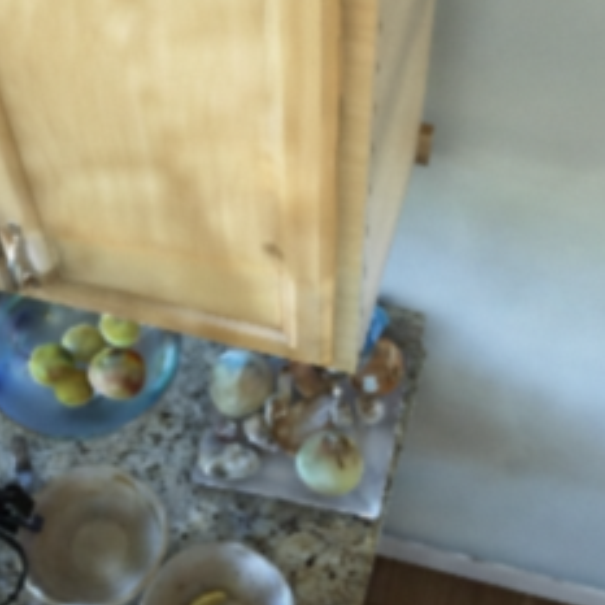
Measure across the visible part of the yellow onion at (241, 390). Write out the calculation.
Physical size ≈ 9.0 cm
Endpoints: (241, 351), (241, 414)
Apparent size = 414 − 351 = 63 px
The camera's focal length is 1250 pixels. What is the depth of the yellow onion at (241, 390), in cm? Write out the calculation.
Distance = focal length × physical size ÷ apparent size = 1250 × 9.0 ÷ 63 = 178.6 cm
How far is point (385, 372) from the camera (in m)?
1.787
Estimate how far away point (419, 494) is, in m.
2.372
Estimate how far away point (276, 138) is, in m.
1.005
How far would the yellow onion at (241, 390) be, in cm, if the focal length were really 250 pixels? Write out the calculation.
Distance = focal length × physical size ÷ apparent size = 250 × 9.0 ÷ 63 = 35.7 cm
